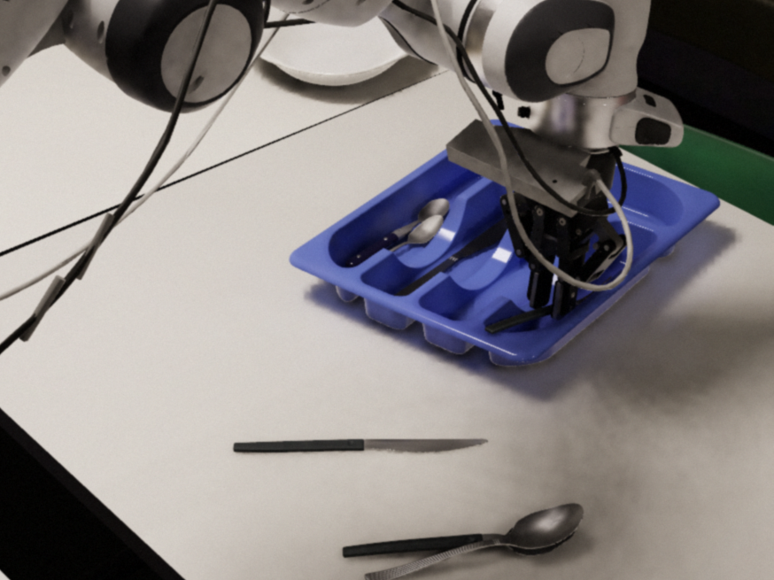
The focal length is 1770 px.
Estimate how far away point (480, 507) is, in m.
1.450
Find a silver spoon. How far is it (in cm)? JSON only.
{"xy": [553, 530], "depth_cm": 140.6}
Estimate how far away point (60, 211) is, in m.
1.851
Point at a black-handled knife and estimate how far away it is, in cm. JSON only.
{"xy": [303, 447], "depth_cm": 151.6}
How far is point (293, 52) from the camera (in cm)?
211.3
